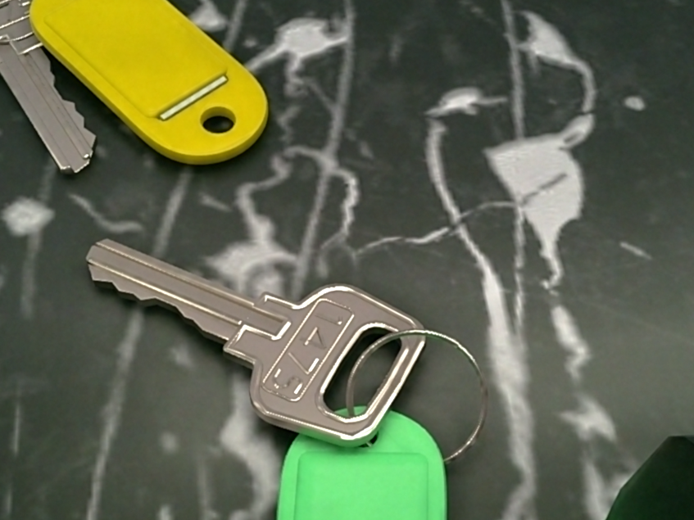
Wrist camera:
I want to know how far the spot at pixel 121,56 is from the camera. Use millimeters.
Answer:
It's about 179 millimeters away.
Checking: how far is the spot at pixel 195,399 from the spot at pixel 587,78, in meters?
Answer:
~0.086 meters
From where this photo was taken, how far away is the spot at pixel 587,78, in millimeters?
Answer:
About 183 millimeters from the camera.
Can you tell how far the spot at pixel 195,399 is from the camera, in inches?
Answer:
Estimated at 5.9 inches.
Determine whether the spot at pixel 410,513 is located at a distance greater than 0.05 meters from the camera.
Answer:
Yes.
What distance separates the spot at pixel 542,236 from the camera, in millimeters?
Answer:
It's 165 millimeters away.
